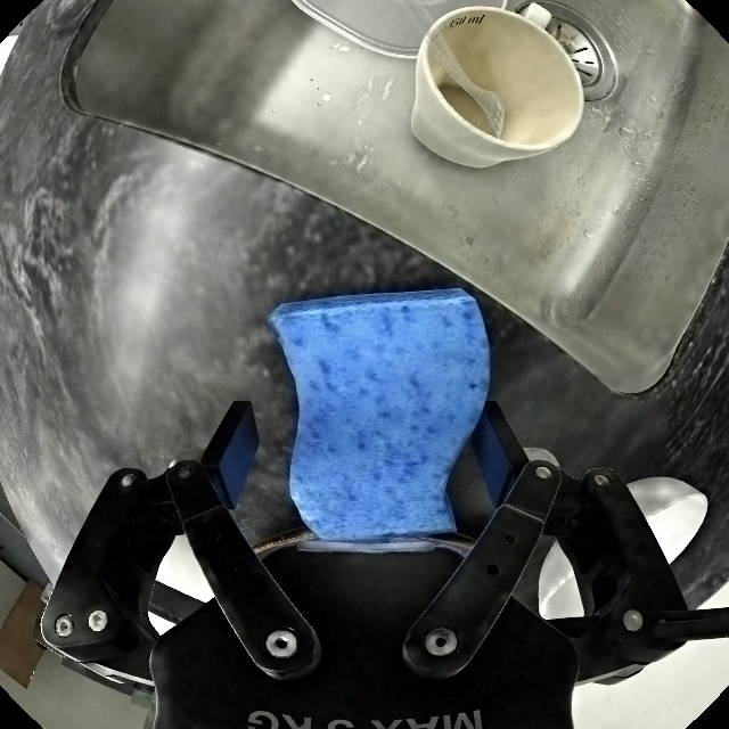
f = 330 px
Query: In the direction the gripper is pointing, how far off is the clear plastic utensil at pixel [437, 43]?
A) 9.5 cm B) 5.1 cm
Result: B
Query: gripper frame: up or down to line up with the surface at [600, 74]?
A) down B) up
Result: B
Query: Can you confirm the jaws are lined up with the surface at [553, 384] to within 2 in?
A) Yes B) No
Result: B
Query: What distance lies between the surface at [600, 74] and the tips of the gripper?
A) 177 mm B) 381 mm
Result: B
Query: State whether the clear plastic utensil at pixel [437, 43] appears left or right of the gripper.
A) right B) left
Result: A
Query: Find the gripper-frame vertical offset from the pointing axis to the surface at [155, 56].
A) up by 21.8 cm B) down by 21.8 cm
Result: A
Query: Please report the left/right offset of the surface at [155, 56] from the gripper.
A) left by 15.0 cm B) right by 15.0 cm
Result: A
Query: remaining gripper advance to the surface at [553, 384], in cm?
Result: 0.7 cm.
